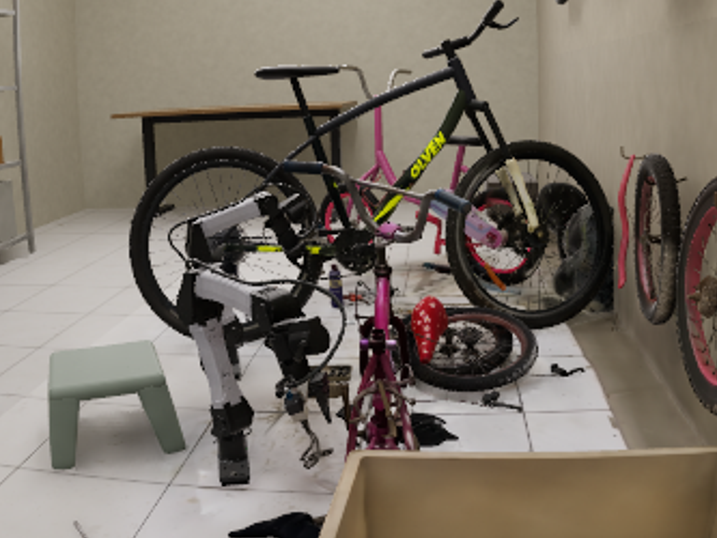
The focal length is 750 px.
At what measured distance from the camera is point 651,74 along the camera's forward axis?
2043 mm

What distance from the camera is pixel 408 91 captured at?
2403 millimetres

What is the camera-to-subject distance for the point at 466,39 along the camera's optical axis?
239.5cm

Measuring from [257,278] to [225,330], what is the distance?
114.3 centimetres

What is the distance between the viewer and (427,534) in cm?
131.3

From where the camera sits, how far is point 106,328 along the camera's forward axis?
2695 millimetres

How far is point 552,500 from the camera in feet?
4.14

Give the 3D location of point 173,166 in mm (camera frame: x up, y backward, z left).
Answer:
(332, -2397, 612)

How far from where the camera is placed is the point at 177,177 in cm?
241.4

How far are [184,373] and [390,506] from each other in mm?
1118

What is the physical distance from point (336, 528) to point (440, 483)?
0.897 ft

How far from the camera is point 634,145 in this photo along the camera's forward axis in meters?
2.30

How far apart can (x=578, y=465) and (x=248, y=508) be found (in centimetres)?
68.5

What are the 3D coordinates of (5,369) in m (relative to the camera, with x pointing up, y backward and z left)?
(-0.339, -2.284, 1.173)

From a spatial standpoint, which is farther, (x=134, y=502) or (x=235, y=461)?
(x=235, y=461)

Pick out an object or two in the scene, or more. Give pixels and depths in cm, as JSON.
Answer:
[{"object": "bicycle wheel", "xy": [420, 369], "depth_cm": 206.4}, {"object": "black mountain bike", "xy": [545, 151], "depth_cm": 249.7}, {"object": "pale green plastic stool", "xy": [102, 371], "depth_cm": 174.3}]
